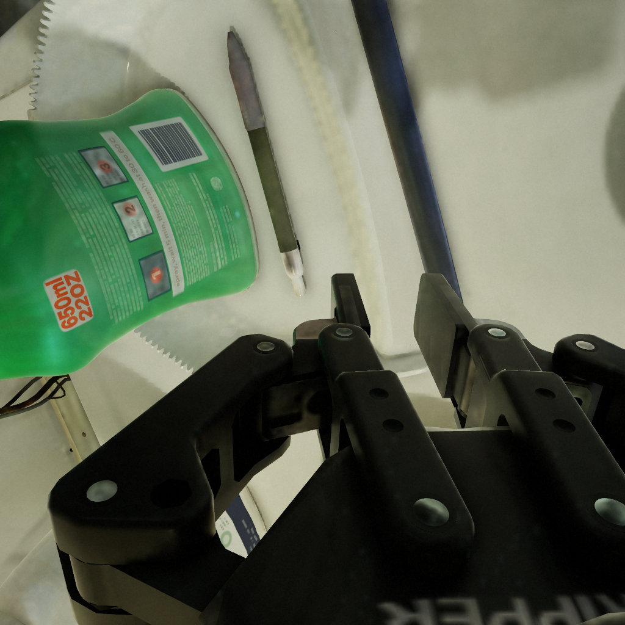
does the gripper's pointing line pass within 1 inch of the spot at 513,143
No.
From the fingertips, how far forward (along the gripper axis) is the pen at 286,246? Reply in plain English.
The pen at 286,246 is 5.3 inches ahead.
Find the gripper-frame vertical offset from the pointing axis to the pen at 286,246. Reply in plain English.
You'd move 1.2 inches down.
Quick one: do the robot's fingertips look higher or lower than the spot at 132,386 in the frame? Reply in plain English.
In the frame, the robot's fingertips appear higher than the spot at 132,386.
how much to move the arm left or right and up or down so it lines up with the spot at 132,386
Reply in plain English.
6.2 inches to the left and 7.1 inches down.
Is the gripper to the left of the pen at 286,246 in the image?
No.
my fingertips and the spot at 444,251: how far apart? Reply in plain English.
About 4.4 inches straight-line.
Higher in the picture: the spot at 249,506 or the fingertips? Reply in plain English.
The fingertips are higher in the picture.
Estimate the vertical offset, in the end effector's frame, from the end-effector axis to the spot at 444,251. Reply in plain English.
You'd move 0.8 inches down.
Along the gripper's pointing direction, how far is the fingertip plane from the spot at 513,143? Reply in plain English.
The spot at 513,143: 3.6 inches.
